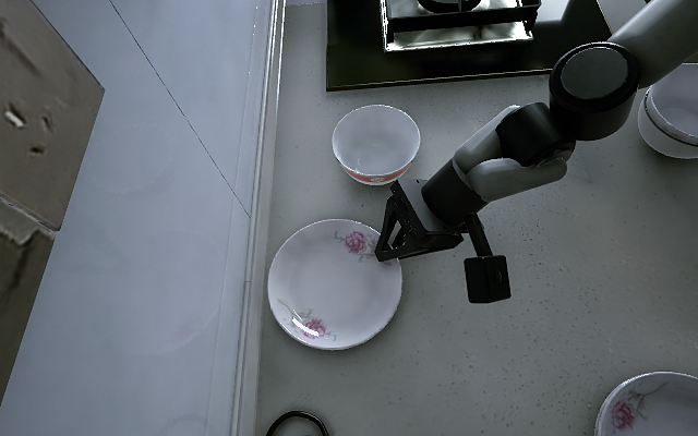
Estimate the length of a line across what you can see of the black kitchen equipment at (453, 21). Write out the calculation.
Physical span ≈ 21.3 cm
Edges: (388, 21), (535, 21)
Span in the image = 535 - 388 = 147 px
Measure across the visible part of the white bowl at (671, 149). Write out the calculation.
Physical span ≈ 7.9 cm
Edges: (640, 106), (683, 157)
Span in the image = sqrt((683 - 640)^2 + (157 - 106)^2) = 67 px
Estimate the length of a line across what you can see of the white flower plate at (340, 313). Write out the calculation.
Physical span ≈ 15.2 cm
Edges: (295, 233), (372, 337)
Span in the image = sqrt((372 - 295)^2 + (337 - 233)^2) = 129 px
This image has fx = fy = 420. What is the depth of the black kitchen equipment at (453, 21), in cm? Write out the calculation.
Depth = focal length * physical span / span in the image = 420 * 21.3 / 147 = 60.9 cm
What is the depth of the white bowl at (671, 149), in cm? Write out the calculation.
Depth = focal length * physical span / span in the image = 420 * 7.9 / 67 = 49.5 cm
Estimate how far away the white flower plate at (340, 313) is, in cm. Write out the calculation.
Depth = focal length * physical span / span in the image = 420 * 15.2 / 129 = 49.5 cm
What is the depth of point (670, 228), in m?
0.492
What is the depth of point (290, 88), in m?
0.645
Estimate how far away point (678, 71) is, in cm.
51.4
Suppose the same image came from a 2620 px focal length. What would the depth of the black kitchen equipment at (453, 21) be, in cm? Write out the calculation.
Depth = focal length * physical span / span in the image = 2620 * 21.3 / 147 = 379.6 cm
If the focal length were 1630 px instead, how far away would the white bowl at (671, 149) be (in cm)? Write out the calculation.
Depth = focal length * physical span / span in the image = 1630 * 7.9 / 67 = 192.2 cm
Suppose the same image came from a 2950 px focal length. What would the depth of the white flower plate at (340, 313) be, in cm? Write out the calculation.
Depth = focal length * physical span / span in the image = 2950 * 15.2 / 129 = 347.6 cm
